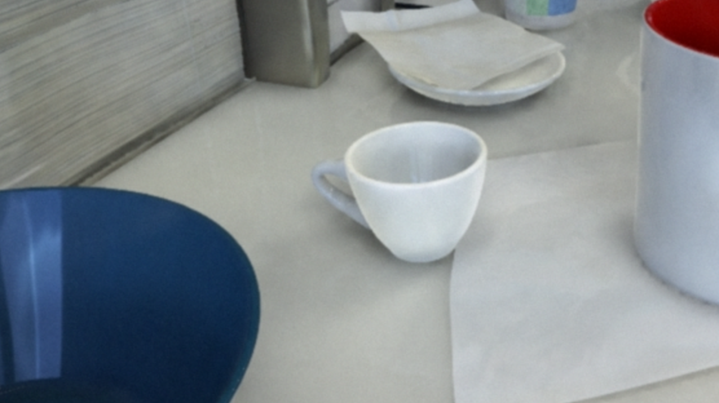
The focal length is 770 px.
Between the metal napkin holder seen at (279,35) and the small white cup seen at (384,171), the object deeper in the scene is the metal napkin holder.
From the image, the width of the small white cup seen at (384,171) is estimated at six centimetres.
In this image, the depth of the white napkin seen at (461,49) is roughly fifty-five centimetres.
